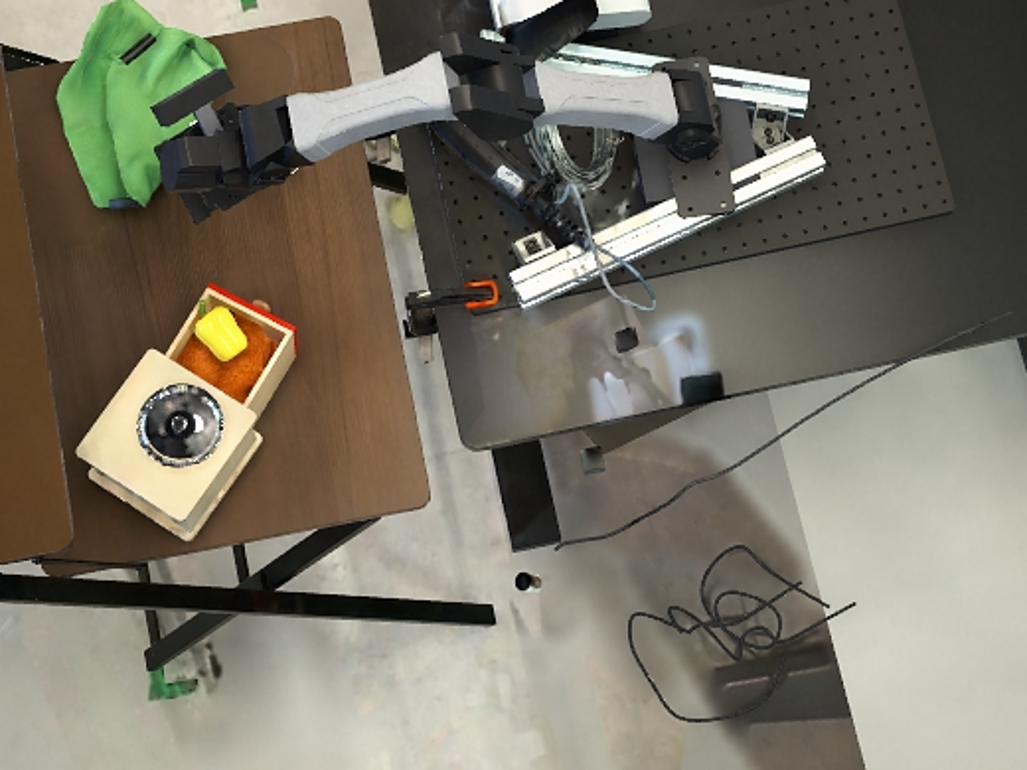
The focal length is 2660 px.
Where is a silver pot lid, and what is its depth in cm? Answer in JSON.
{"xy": [190, 415], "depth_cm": 301.7}
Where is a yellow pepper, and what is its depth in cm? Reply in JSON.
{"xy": [216, 328], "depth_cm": 306.1}
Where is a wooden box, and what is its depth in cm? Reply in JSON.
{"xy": [145, 482], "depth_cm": 299.6}
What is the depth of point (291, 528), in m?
3.104
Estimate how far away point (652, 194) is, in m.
3.158
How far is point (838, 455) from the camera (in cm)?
390.0
